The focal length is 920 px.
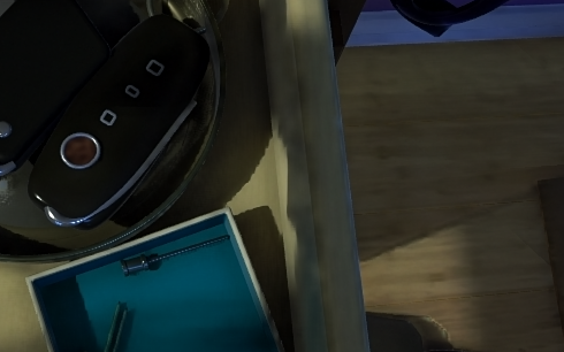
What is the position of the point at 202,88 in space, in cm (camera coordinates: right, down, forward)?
(-2.9, -3.2, 34.2)

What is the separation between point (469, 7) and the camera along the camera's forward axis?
1037 mm

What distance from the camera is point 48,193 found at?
301 mm

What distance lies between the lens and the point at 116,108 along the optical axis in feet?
1.034

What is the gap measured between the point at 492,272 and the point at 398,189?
0.609ft

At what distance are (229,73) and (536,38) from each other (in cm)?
122.0

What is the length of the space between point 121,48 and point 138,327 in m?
0.097

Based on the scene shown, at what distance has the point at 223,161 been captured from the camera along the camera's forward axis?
337 millimetres

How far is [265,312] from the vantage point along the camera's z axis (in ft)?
1.007

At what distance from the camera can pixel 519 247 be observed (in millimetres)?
1377

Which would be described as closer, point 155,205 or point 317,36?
point 317,36

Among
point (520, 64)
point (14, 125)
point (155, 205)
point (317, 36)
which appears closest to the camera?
point (317, 36)

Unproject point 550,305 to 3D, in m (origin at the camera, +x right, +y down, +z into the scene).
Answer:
(0.401, 0.193, 1.358)

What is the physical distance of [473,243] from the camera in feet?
4.496

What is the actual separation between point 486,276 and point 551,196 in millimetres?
166

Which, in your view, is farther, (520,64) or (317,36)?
(520,64)

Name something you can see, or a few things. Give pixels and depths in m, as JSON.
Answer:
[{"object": "small metal pin", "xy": [128, 265], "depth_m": 0.316}, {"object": "key fob", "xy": [117, 160], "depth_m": 0.310}]

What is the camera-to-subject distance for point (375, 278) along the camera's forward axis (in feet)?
4.392
